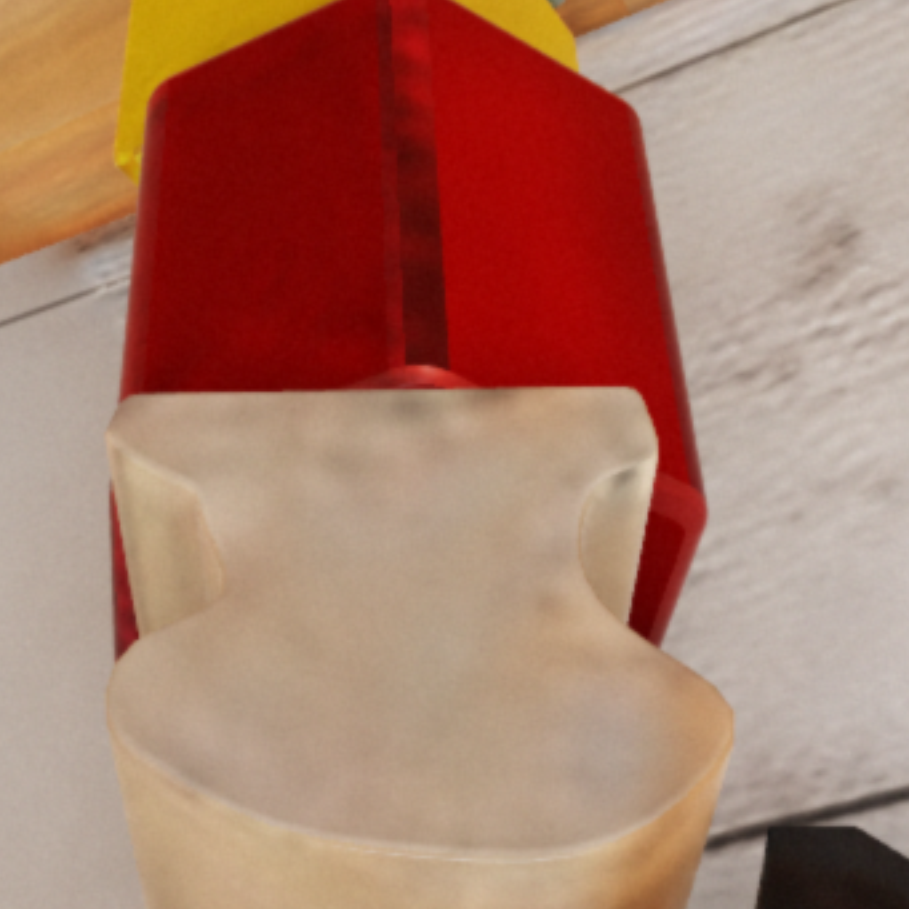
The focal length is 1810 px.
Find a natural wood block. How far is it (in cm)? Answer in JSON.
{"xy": [470, 889], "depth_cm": 8.6}
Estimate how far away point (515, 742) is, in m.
0.088
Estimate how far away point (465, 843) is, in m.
0.084
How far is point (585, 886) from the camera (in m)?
0.086
